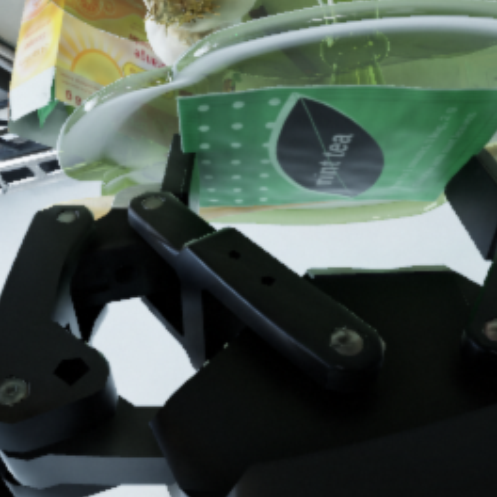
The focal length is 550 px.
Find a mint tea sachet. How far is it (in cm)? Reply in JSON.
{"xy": [304, 140], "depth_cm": 13.9}
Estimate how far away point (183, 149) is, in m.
0.145
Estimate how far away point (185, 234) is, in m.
0.107
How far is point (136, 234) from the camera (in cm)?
11.8
